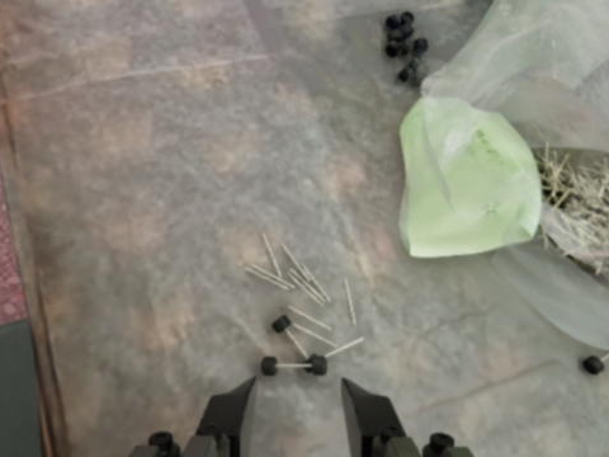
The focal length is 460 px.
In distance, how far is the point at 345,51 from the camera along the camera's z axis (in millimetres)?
281

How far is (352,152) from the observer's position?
0.859 ft

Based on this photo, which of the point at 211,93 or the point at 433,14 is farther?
the point at 433,14

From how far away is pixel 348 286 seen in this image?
23.9 centimetres

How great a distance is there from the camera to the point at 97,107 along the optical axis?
24.1cm

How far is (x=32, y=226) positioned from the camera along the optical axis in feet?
0.720

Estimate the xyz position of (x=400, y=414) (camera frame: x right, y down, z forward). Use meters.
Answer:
(0.047, 0.091, 0.225)

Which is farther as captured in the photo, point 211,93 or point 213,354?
point 211,93

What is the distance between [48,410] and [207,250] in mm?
98

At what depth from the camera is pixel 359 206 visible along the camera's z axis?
253 mm

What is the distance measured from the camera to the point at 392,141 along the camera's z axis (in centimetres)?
26.8

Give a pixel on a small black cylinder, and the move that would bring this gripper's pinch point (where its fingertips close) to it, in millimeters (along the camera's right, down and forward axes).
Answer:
(319, 366), offset (9, -3, 14)

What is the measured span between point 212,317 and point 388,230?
10.5cm

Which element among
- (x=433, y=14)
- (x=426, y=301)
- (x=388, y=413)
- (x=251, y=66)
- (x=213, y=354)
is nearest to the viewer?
(x=388, y=413)

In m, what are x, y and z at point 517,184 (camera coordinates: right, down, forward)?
(0.108, -0.022, 0.235)

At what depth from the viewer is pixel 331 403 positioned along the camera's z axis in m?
0.220

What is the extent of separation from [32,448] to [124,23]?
58.2 cm

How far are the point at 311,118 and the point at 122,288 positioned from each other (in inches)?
5.38
